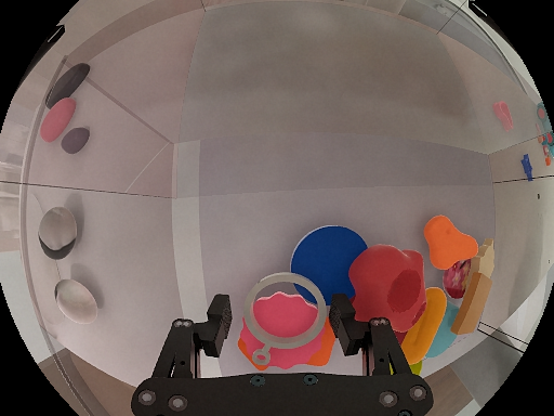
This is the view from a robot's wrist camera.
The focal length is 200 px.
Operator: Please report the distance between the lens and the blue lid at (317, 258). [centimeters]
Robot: 11
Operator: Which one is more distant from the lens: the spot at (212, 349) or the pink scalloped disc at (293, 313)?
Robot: pink scalloped disc at (293, 313)
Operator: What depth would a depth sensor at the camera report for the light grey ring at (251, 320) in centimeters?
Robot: 10
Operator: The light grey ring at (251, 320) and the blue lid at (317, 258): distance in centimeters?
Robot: 5
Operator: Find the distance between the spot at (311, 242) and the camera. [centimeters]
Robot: 11
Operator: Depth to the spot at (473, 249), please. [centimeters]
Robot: 11
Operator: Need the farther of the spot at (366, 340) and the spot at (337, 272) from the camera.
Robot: spot at (337, 272)
